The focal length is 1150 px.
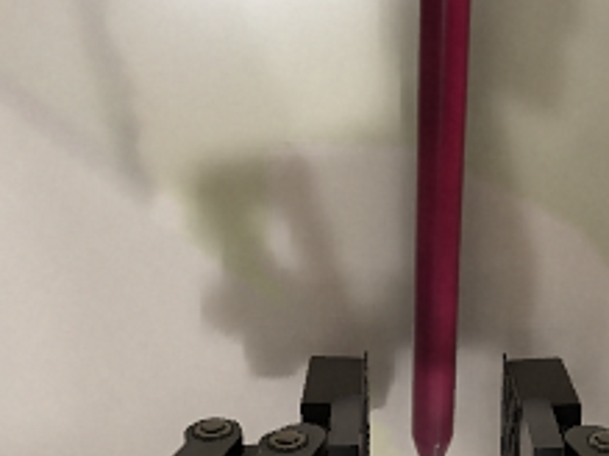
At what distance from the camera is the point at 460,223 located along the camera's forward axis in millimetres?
163

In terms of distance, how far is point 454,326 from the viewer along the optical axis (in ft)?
0.560

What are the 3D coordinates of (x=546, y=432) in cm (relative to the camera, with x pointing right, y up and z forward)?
(3.1, -2.6, 14.5)

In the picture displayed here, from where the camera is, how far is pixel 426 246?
0.537 ft

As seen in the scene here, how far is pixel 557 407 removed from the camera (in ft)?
0.501

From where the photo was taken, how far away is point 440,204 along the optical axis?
0.160 m

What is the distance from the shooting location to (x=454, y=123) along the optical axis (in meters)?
0.155

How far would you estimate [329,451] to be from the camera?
0.144 metres

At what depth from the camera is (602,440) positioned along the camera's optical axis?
141 millimetres

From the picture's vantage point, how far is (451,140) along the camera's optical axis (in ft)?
0.510
